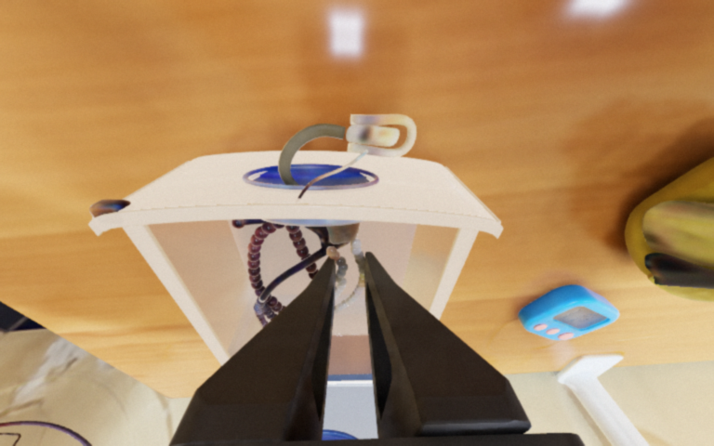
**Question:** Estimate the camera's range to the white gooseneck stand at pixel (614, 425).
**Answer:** 25.5 centimetres

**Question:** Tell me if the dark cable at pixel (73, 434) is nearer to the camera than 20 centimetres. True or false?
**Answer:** false

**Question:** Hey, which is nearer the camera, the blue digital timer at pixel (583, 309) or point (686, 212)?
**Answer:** point (686, 212)

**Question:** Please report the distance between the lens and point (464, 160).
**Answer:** 12.0 centimetres

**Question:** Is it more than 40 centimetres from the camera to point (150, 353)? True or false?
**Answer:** false

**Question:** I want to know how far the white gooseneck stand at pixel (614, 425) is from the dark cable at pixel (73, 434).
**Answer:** 67.0 centimetres

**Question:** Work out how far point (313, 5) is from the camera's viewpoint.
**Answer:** 8.2 centimetres

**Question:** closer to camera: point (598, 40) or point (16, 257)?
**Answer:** point (598, 40)

